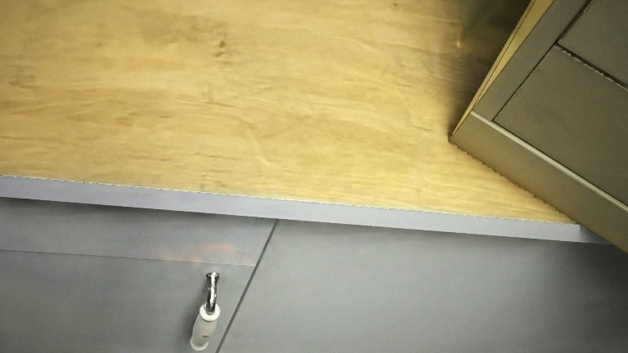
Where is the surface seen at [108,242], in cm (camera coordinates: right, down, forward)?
(-16.4, 5.3, 55.2)

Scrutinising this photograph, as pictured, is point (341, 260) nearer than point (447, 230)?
No

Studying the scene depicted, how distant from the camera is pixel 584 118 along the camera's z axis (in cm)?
44.7

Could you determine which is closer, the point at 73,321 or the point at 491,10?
the point at 491,10

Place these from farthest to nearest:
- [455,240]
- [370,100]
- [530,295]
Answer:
[530,295], [455,240], [370,100]

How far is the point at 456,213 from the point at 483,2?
0.228 meters

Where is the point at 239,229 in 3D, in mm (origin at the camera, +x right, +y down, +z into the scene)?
(-58, 41, 543)

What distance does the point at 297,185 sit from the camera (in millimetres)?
470

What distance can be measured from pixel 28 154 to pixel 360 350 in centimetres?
52.3

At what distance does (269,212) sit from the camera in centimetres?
47.7

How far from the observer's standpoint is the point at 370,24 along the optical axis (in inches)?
22.38

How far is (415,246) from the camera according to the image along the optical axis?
590 mm

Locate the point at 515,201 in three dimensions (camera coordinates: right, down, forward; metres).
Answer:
(0.149, 0.018, 0.511)

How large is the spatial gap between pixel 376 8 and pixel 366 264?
22.3cm

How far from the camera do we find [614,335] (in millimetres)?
834

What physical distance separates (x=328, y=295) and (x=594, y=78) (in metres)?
0.349

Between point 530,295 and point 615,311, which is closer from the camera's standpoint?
point 530,295

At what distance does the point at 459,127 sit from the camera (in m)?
0.508

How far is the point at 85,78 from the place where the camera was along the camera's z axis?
1.548ft

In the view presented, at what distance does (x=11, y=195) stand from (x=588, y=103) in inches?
14.62

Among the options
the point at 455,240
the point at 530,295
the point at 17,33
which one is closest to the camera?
the point at 17,33

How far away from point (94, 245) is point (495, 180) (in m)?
0.318

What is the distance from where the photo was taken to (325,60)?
53.6cm
